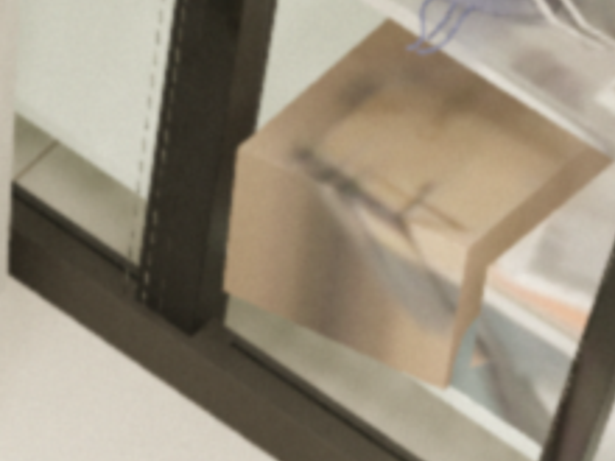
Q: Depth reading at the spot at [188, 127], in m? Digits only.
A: 3.29
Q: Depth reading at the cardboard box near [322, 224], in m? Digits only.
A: 3.25
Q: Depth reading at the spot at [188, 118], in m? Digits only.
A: 3.29
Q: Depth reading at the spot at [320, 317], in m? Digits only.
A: 3.33
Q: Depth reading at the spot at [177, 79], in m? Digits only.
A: 3.26
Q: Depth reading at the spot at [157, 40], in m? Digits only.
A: 3.25
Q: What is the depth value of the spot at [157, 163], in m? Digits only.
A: 3.35
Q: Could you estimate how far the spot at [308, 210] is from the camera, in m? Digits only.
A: 3.25
